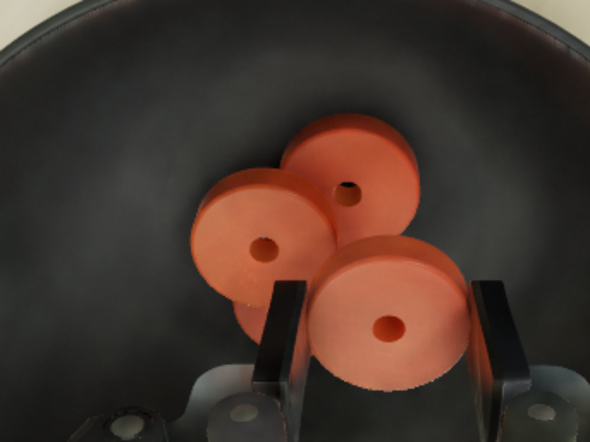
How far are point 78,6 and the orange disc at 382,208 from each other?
The distance is about 3.9 inches.
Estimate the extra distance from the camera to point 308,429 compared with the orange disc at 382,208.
I'd say 1.6 inches.
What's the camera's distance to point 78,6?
About 5.2 inches.
